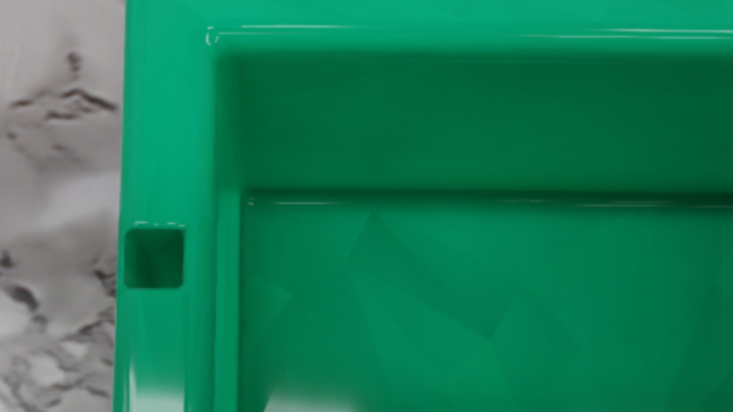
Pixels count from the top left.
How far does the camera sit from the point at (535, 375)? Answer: approx. 8.6 in
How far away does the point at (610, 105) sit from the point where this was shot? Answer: approx. 6.7 in
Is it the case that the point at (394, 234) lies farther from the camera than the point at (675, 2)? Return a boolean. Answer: true
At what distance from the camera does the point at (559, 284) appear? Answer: approx. 8.8 in
